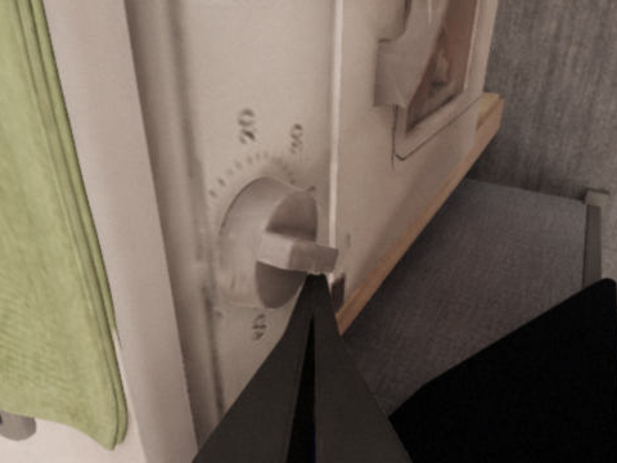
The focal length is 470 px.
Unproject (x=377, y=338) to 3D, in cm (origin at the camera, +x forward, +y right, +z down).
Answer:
(38.2, 5.7, 8.8)

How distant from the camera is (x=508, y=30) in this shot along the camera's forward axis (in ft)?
1.943

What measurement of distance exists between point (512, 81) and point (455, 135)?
0.306m

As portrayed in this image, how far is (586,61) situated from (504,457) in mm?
504

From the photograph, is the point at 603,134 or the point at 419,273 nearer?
the point at 419,273

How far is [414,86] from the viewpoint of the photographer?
0.196 meters

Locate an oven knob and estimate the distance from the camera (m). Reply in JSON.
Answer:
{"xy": [252, 265], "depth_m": 0.134}

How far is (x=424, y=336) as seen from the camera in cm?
38.4

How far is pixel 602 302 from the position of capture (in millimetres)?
412

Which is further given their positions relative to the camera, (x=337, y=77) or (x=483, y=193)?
(x=483, y=193)

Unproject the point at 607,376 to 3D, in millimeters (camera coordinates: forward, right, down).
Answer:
(333, 222, 107)

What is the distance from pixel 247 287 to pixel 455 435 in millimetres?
221

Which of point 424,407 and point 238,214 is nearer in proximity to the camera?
point 238,214

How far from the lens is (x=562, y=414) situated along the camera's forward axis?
0.997 feet

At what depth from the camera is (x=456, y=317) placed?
1.329 feet

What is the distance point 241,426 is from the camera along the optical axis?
107mm

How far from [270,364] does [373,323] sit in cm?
28.8

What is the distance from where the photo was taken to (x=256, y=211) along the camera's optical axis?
5.37 inches
